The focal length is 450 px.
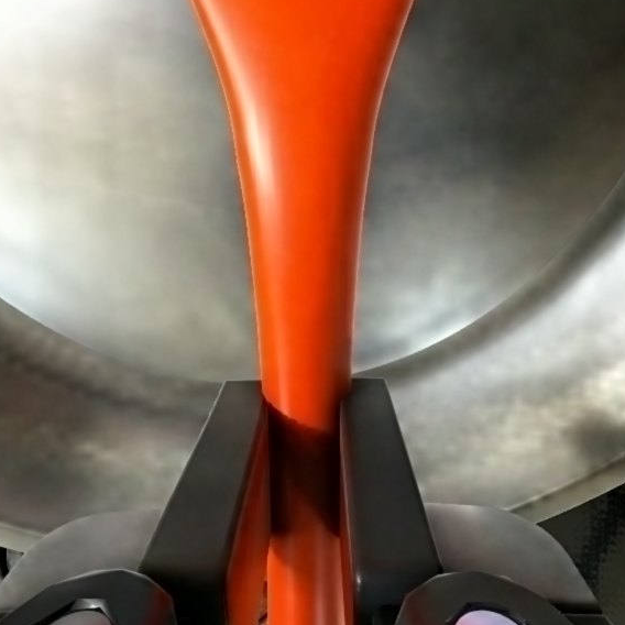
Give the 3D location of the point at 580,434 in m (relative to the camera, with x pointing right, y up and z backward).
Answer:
(0.078, -0.035, -0.126)

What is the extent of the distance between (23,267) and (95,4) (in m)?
0.07

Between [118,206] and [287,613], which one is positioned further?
[118,206]

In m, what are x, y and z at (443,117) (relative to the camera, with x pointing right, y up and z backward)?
(0.036, 0.052, -0.121)

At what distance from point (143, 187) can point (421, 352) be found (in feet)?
0.33

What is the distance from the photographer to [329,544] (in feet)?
0.20

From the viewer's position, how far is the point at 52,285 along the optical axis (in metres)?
0.14

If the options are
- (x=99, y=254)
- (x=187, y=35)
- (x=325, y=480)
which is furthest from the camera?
(x=99, y=254)

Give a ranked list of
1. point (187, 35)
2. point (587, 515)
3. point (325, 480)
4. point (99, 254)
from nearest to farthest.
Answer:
point (325, 480) < point (187, 35) < point (99, 254) < point (587, 515)

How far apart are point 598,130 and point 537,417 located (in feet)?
0.28

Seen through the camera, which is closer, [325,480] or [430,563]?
[430,563]

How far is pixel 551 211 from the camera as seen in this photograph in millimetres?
132

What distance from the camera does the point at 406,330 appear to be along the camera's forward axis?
0.15m

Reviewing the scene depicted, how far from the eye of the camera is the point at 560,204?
131 mm

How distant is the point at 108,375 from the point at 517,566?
0.473ft

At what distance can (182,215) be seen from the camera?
131 mm

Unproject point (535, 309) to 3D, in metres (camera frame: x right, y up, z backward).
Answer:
(0.072, 0.001, -0.142)

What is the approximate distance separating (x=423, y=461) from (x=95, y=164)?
0.13 metres

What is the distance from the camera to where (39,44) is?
0.374 feet

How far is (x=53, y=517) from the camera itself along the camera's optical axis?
0.427 ft

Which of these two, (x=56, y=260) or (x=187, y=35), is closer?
(x=187, y=35)

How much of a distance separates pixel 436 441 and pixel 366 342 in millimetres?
40

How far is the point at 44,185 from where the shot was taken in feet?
0.42
